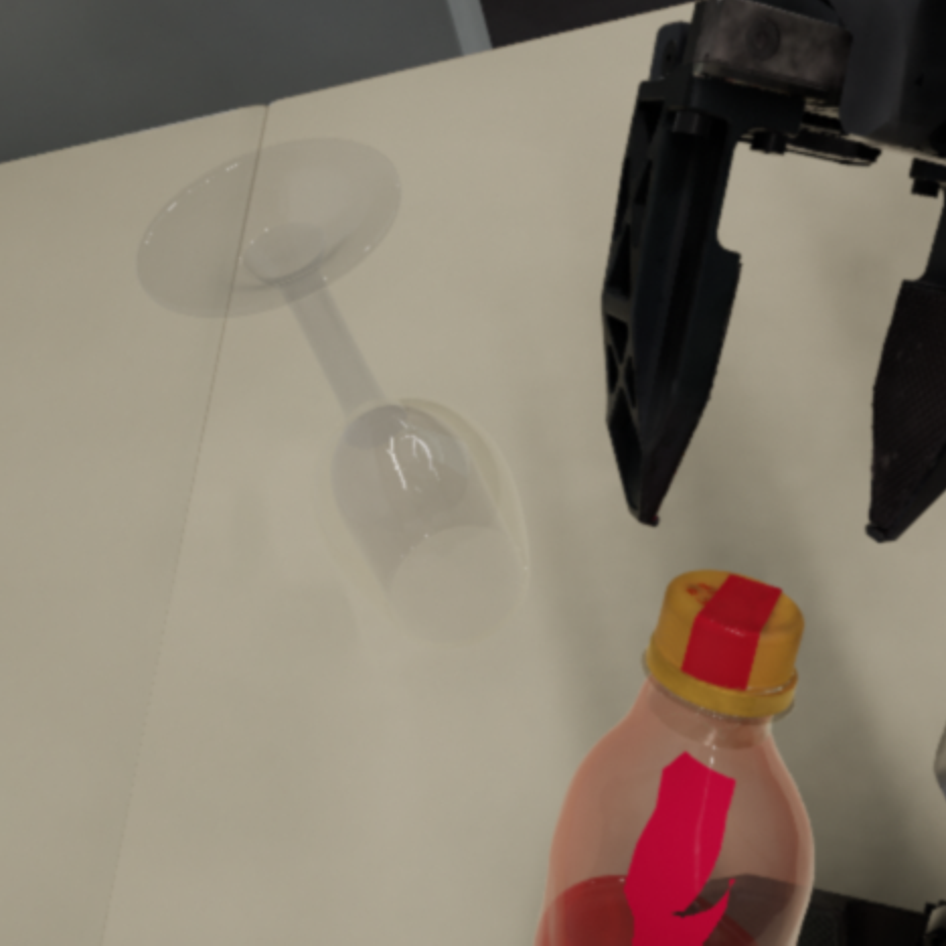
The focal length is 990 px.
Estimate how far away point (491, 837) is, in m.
0.319
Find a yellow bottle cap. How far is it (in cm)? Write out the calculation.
Location: (738, 635)
Edges: (660, 611), (797, 649)
Apparent size = sqrt((797 - 660)^2 + (649 - 611)^2) = 142 px
True size: about 2.8 cm
Distance from the camera = focal length * true size / apparent size = 990 * 2.8 / 142 = 19.5 cm
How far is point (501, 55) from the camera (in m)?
0.639
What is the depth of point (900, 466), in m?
0.203
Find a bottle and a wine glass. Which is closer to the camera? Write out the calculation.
Bottle: pixel (631, 847), depth: about 19.3 cm
Wine glass: pixel (424, 513), depth: about 30.8 cm
Comparison: 19.3 < 30.8
Answer: bottle
